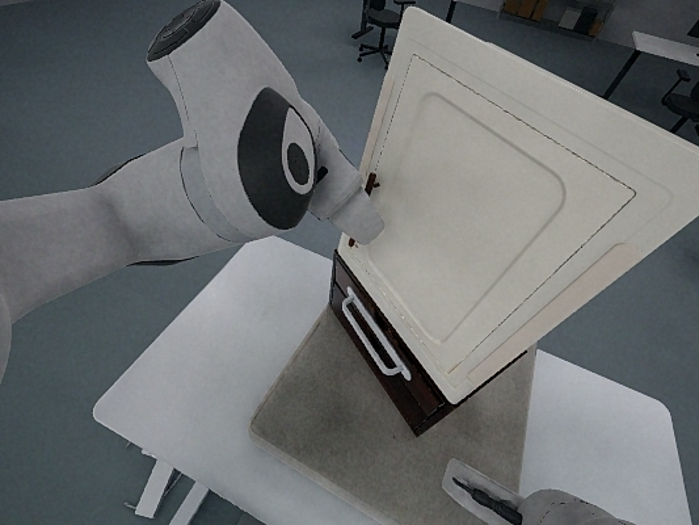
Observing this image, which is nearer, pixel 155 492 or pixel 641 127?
pixel 641 127

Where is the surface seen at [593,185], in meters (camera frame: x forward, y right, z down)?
(0.259, 0.198, -0.062)

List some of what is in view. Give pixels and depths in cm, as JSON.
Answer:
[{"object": "power strip", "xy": [146, 505], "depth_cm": 119.9}, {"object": "cream cupboard", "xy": [544, 222], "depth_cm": 30.1}]

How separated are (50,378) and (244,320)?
4.291 feet

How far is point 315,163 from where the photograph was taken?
27.2 centimetres

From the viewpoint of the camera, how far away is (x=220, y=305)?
83.7 cm

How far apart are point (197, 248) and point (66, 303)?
1.964 metres

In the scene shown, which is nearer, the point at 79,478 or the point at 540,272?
the point at 540,272

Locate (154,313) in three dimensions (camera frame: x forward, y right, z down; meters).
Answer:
(1.705, -1.030, 0.267)

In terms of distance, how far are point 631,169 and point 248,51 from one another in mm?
298

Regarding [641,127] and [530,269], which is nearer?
[641,127]

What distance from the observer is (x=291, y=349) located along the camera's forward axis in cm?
78.3

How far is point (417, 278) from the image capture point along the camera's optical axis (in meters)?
0.471

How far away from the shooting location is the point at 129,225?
249 millimetres

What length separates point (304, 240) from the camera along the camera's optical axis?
6.990 feet

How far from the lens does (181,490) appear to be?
1.261 metres

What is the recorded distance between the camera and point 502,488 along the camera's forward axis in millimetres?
324

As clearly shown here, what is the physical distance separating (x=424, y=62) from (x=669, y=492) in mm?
981
